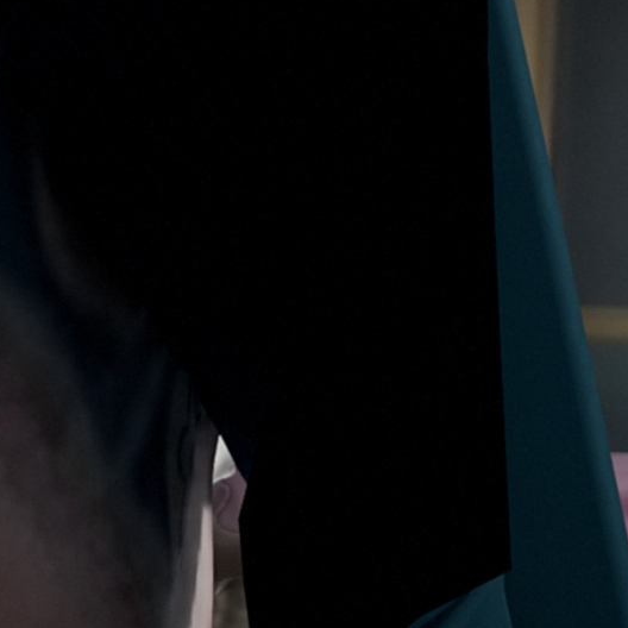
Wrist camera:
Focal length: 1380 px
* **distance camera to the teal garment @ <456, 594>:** 5.8 inches
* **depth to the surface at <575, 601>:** 9.8 inches
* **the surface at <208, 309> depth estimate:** 10.4 inches
